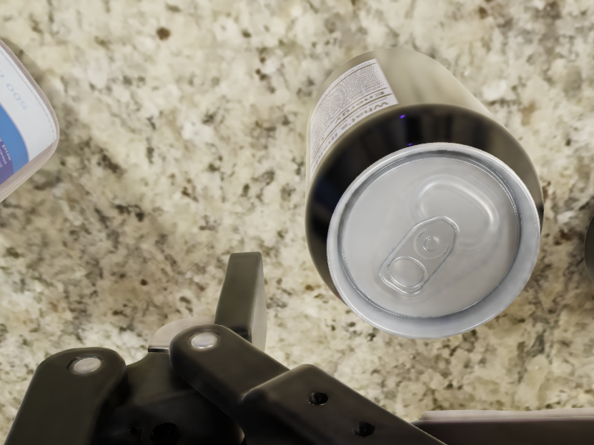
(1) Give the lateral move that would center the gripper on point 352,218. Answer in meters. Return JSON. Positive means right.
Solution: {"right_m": -0.021}
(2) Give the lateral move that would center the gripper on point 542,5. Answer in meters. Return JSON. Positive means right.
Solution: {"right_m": 0.059}
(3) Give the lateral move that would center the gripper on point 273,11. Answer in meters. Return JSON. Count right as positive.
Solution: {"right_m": -0.045}
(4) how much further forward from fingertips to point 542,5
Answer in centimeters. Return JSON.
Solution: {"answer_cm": 12.4}
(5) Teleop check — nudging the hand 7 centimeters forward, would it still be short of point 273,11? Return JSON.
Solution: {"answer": true}
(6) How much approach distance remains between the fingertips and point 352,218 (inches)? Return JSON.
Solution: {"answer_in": 0.2}
